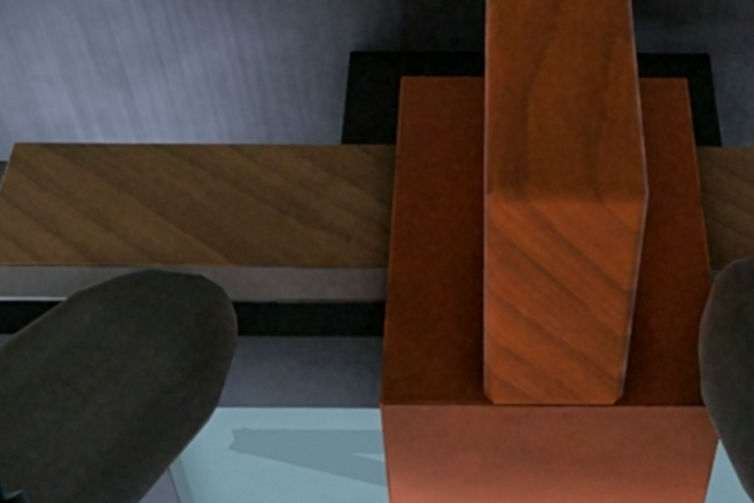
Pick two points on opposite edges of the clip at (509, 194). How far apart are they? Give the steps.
True size ≈ 3.0 cm
Endpoints: (393, 194), (700, 196)
Size in pixels = sqrt((700 - 393)^2 + (196 - 194)^2) = 307 px
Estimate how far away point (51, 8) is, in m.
0.20
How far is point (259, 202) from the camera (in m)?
0.15
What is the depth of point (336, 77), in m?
0.21
